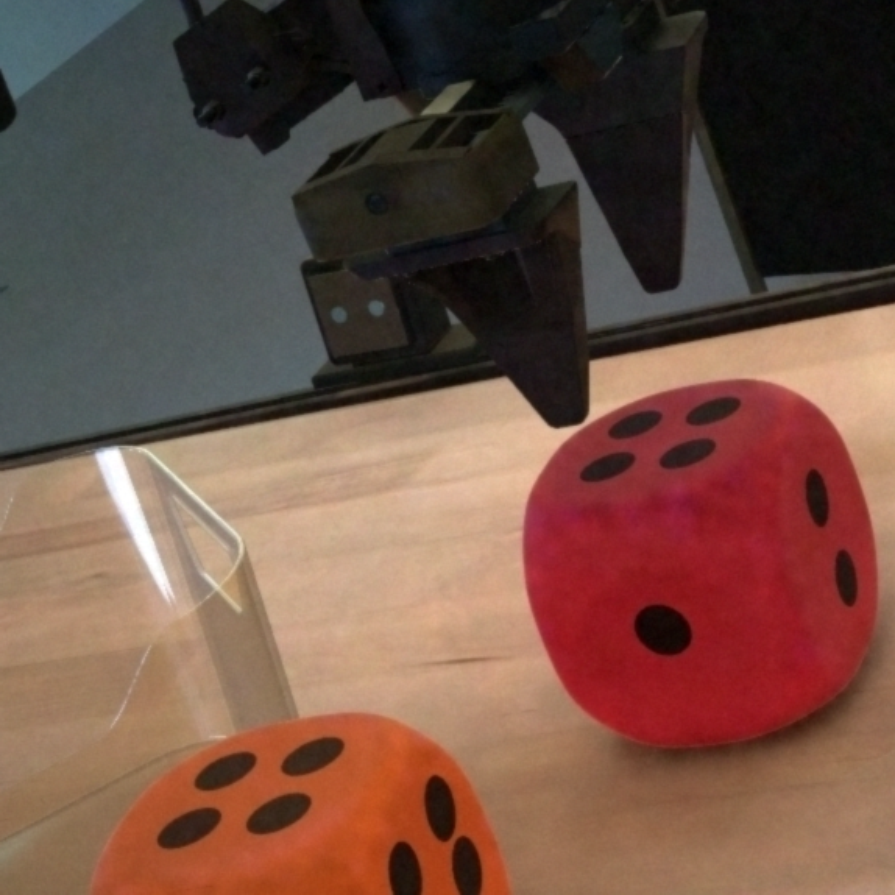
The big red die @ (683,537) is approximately 10.7cm in width.
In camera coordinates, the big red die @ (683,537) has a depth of 75.9cm.
